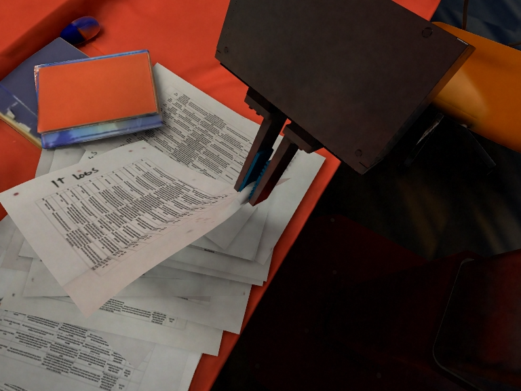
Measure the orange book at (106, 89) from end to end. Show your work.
Actual size: about 19.4 cm
Opposite edges: (38, 101), (152, 82)
Size in pixels = sqrt((152 - 38)^2 + (101 - 82)^2) = 116 px
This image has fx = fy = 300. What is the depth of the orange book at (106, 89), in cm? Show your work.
Depth = focal length * actual size / size in pixels = 300 * 19.4 / 116 = 50.2 cm
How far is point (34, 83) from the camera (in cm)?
54.4
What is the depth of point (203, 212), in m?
0.302
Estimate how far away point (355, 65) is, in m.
0.168
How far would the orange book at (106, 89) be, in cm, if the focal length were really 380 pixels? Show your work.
Depth = focal length * actual size / size in pixels = 380 * 19.4 / 116 = 63.6 cm
